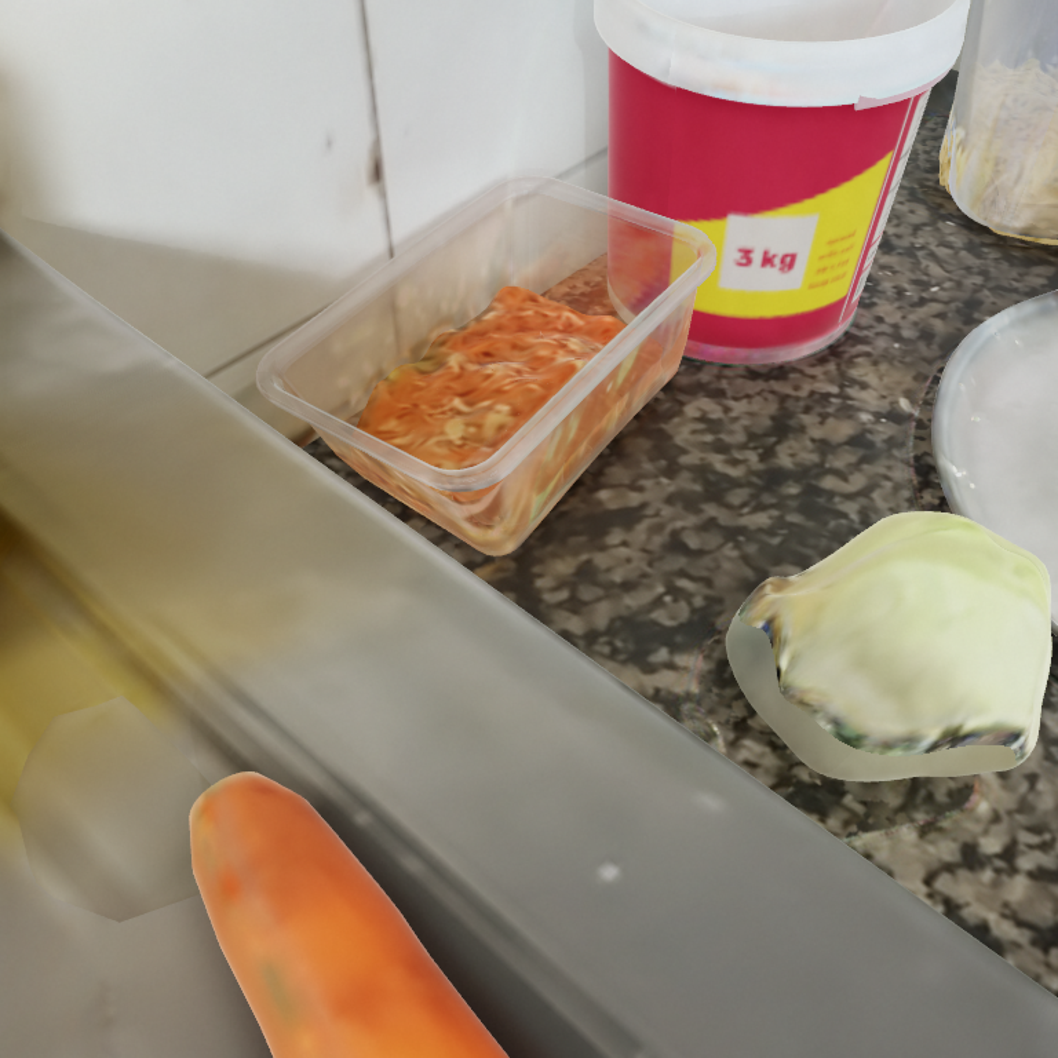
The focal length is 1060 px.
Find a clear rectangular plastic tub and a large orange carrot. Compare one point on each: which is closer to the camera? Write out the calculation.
Clear rectangular plastic tub: at (605, 233), depth ≈ 56.6 cm
Large orange carrot: at (291, 933), depth ≈ 18.2 cm
Compare the depths: 18.2 < 56.6
Answer: large orange carrot
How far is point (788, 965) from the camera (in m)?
0.200
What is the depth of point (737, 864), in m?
0.214
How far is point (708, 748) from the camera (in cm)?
23.2
